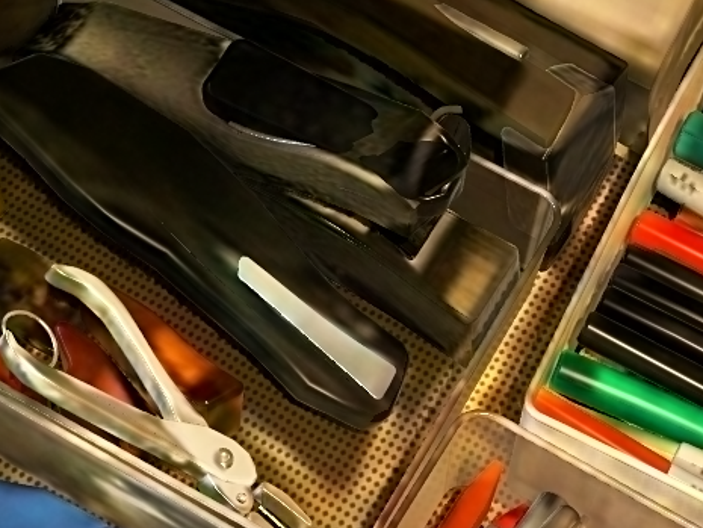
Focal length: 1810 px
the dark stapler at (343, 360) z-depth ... 57.5 centimetres
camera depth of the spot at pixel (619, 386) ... 56.7 centimetres
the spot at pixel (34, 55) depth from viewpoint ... 59.5 centimetres
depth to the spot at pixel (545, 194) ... 59.3 centimetres
